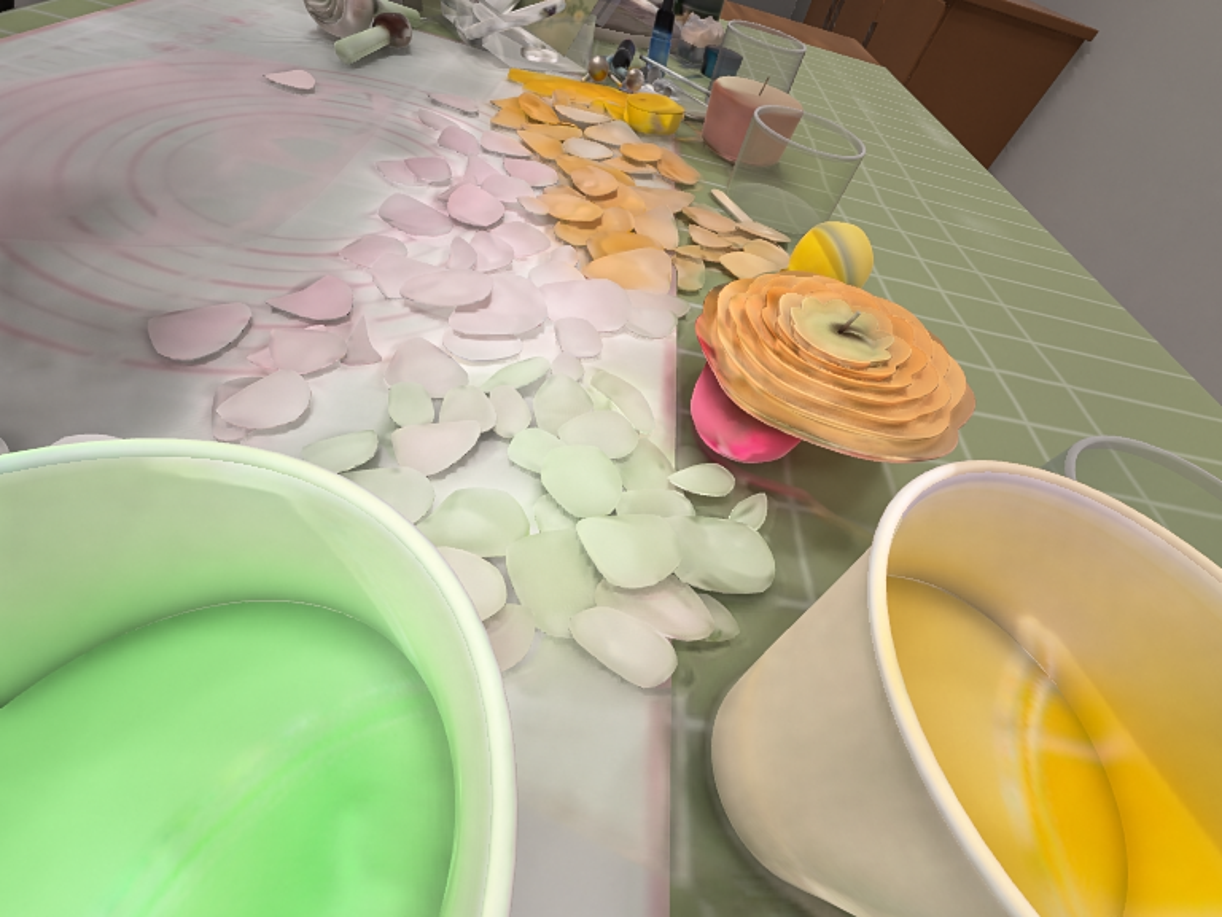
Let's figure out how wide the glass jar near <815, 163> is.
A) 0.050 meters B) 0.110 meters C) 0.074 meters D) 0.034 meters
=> C) 0.074 meters
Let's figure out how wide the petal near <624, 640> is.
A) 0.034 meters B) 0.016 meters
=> B) 0.016 meters
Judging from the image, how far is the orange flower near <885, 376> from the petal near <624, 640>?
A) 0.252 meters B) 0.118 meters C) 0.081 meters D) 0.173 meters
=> B) 0.118 meters
